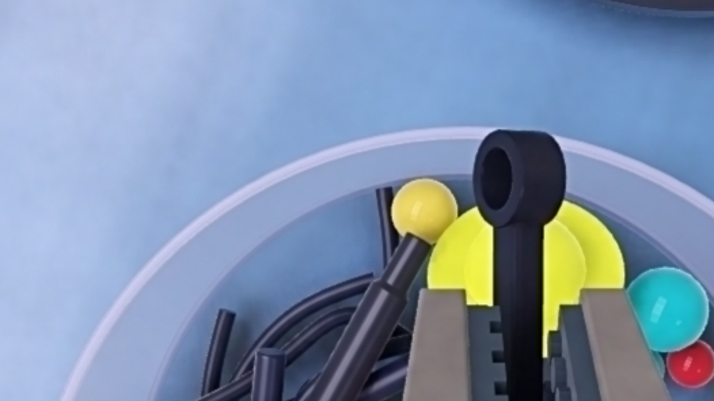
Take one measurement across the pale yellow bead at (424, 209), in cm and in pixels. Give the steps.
Physical size ≈ 1.1 cm
Opposite edges: (393, 202), (455, 217)
Size in the image = √((455 - 393)² + (217 - 202)²) = 64 px
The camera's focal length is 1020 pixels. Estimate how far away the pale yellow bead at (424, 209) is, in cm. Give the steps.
Distance from the camera = focal length × physical size / size in the image = 1020 × 1.1 / 64 = 17.5 cm
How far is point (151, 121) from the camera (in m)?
0.18
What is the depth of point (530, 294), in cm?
9.9
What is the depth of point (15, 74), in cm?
18.0
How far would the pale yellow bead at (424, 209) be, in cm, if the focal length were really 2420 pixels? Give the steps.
Distance from the camera = focal length × physical size / size in the image = 2420 × 1.1 / 64 = 41.6 cm
